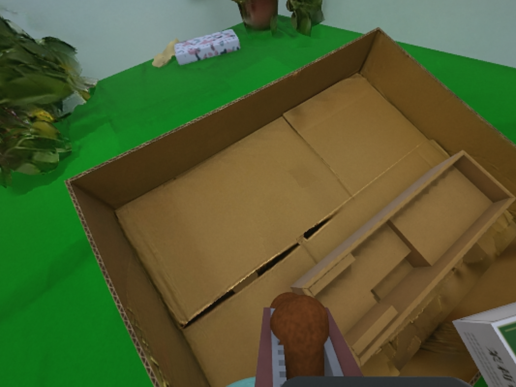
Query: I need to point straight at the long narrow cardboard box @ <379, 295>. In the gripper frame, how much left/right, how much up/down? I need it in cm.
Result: Right: 11.7 cm and down: 7.8 cm
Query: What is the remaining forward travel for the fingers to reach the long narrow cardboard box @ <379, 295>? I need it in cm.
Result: 15.1 cm
